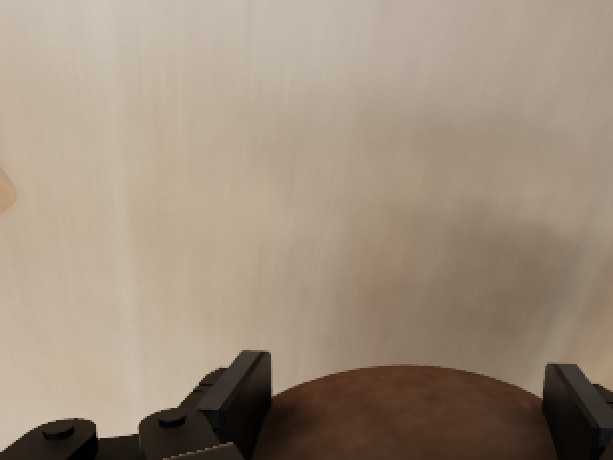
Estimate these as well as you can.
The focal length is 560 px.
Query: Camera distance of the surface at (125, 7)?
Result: Approx. 0.195 m
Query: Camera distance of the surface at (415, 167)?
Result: Approx. 0.205 m
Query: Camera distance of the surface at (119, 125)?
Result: Approx. 0.217 m
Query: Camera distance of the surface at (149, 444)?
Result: Approx. 0.100 m
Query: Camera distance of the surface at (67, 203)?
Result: Approx. 0.238 m
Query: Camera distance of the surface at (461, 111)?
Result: Approx. 0.192 m
